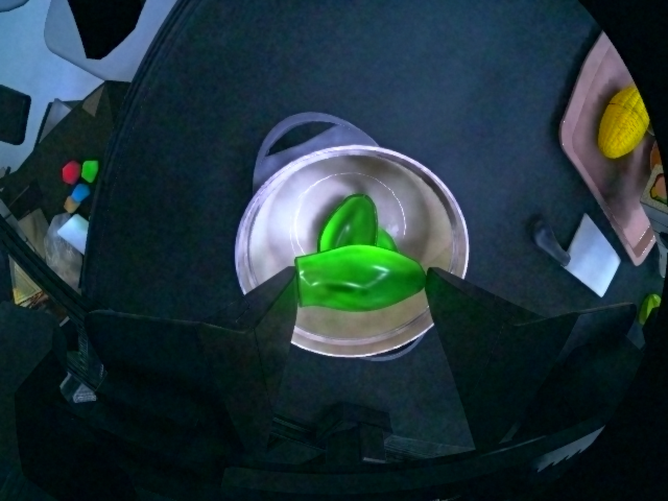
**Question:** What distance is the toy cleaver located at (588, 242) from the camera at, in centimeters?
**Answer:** About 18.6 centimeters.

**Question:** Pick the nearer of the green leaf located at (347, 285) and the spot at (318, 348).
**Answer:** The green leaf located at (347, 285).

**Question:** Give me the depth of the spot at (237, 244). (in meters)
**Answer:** About 0.129 meters.

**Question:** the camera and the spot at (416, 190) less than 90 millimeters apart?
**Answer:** No.

